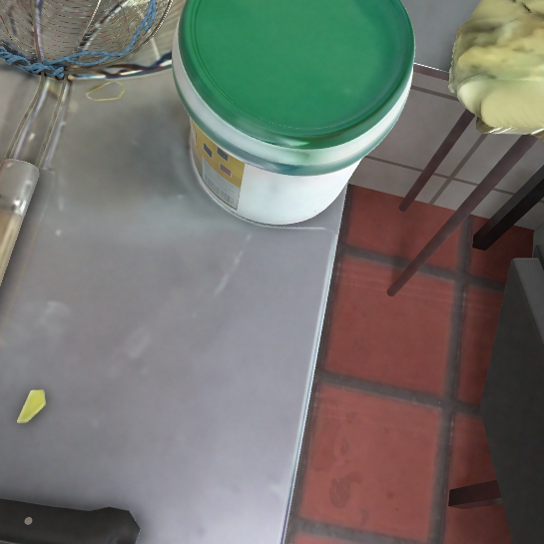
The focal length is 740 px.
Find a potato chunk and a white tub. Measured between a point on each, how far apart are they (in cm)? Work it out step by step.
Potato chunk: at (36, 399), depth ≈ 47.8 cm
White tub: at (233, 172), depth ≈ 49.8 cm
Gap in the image plane ≈ 19.6 cm
Depth gap = 49.8 - 47.8 = 2.0 cm
Distance = sqrt(gap in the image plane^2 + depth gap^2) = sqrt(19.6^2 + 2.0^2) = 19.7 cm
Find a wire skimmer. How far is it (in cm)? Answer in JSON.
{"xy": [16, 201], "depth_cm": 51.5}
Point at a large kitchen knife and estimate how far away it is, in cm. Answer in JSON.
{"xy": [74, 532], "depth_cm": 44.1}
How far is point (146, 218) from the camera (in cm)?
54.5
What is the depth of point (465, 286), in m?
1.556
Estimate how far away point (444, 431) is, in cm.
142.9
